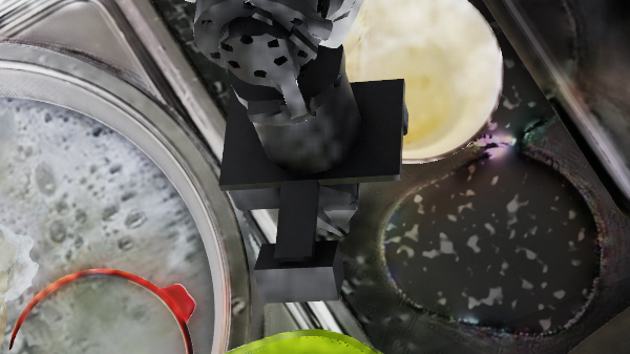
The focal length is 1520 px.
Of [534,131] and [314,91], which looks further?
[534,131]

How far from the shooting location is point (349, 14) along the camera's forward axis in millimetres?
749

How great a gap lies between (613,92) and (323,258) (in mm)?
326

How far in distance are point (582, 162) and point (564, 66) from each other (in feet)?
0.22

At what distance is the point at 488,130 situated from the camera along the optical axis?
1023 millimetres

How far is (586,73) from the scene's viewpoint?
103.3 centimetres

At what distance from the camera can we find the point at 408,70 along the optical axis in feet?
3.35

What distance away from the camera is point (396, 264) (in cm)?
100.1

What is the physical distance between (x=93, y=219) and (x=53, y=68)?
4.24 inches

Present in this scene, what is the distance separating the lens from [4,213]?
103.4 cm

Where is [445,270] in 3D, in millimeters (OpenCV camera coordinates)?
(86, 62, 1002)

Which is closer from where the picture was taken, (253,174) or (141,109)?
(253,174)

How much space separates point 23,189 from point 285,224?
0.30 m

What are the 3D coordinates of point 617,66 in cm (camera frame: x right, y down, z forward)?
(20.6, -7.5, 103.5)

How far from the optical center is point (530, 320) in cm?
99.8

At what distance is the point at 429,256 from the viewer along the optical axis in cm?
100.3

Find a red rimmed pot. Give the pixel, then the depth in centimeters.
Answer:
[182,298], 102.2 centimeters

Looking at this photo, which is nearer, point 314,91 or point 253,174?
point 314,91
